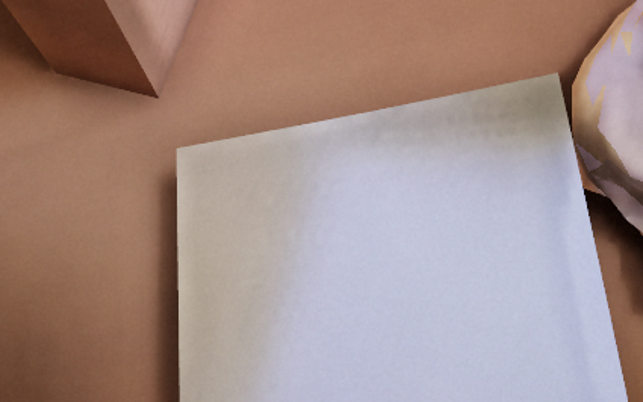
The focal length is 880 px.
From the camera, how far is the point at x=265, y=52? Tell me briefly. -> That's 150 mm.
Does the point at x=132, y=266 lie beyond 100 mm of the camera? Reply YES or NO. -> YES
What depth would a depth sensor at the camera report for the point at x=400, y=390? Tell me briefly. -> It's roughly 114 mm from the lens.
